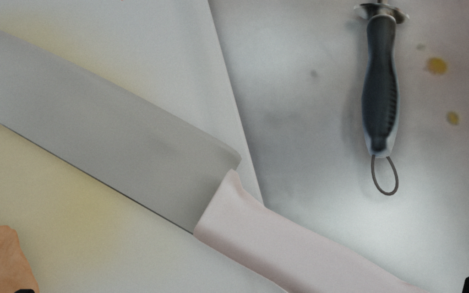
[INFO] the knife sharpening steel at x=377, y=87 fingertip range: 216 mm
[INFO] the white handled kitchen knife at x=133, y=153 forward offset from the fingertips along the gripper's axis: 154 mm
[INFO] the white handled kitchen knife at x=133, y=153 sideways correction: 53 mm left
